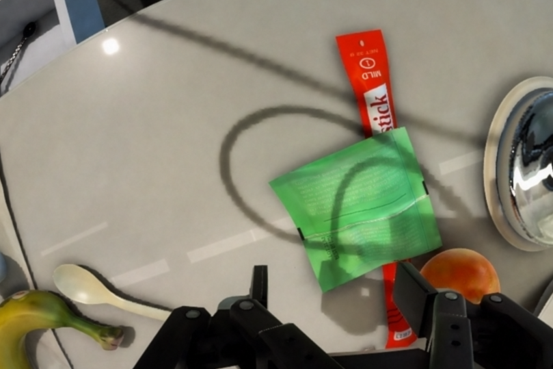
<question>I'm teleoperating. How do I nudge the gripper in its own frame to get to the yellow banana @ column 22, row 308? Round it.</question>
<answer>Left by 24 cm; down by 6 cm; forward by 5 cm</answer>
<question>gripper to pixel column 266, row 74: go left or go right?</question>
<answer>Left</answer>
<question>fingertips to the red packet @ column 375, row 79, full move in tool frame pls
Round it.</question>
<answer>Right by 4 cm; up by 11 cm; forward by 7 cm</answer>
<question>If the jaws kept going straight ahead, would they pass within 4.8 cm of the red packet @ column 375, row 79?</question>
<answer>No</answer>
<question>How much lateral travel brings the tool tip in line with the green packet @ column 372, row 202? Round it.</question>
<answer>Right by 4 cm</answer>
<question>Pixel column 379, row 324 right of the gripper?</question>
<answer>Yes</answer>
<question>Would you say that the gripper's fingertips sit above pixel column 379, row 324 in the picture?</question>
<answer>Yes</answer>
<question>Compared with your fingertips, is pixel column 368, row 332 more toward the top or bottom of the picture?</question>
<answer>Bottom</answer>
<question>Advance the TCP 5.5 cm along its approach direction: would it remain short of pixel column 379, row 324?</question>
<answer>Yes</answer>
